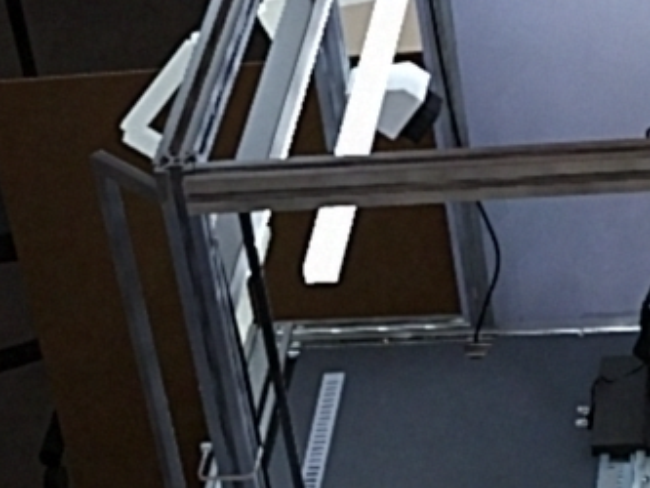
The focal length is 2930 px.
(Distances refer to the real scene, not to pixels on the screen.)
need distance point <518, 180> to point <182, 291>

Approximately 0.29 metres.

Need depth of point <641, 418> from the camera.

Roughly 3.48 metres from the viewpoint.

What is the distance between the camera and point <631, 59>?

It's 3.51 metres away.

Range to point <518, 180>?

Roughly 2.16 metres from the viewpoint.

